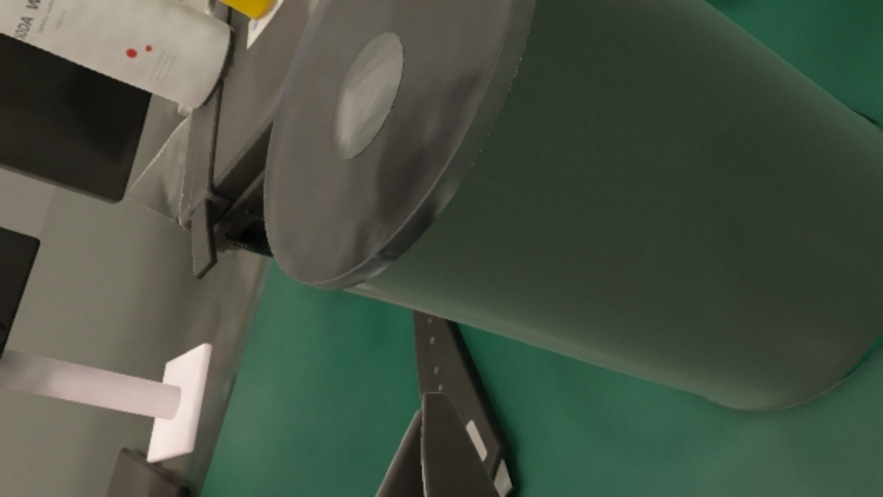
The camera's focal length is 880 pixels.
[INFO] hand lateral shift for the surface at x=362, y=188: Left by 2 centimeters
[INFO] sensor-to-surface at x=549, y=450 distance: 41 centimeters
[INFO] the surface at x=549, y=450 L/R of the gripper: Right
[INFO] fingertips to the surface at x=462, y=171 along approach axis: 9 centimeters
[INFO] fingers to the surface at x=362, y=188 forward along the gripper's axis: 12 centimeters
